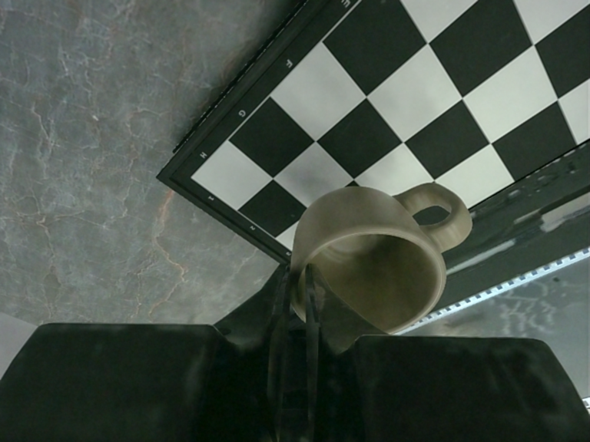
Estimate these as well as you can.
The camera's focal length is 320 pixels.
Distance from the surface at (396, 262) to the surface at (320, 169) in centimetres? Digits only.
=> 7.0
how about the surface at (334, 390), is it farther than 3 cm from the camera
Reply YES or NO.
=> YES.
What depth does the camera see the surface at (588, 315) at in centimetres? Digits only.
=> 34.7
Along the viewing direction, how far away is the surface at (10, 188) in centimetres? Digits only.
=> 24.6
